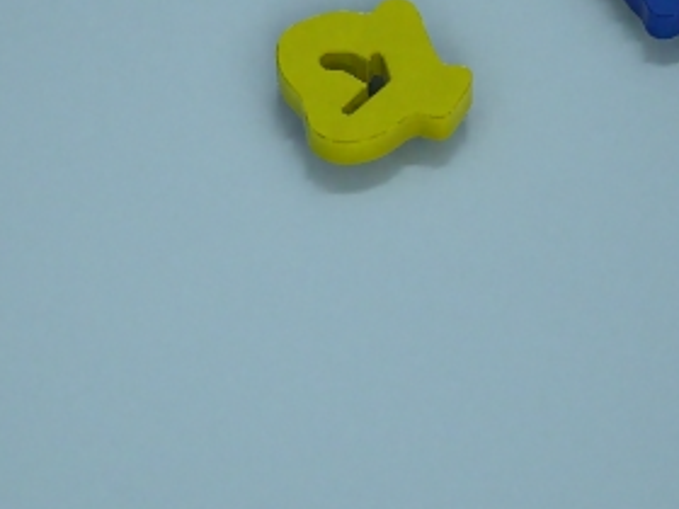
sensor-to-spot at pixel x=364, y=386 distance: 698 millimetres
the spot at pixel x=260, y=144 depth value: 732 millimetres
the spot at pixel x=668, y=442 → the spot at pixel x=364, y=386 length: 60 millimetres
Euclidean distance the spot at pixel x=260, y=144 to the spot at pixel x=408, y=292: 48 millimetres
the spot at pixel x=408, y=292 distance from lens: 710 millimetres
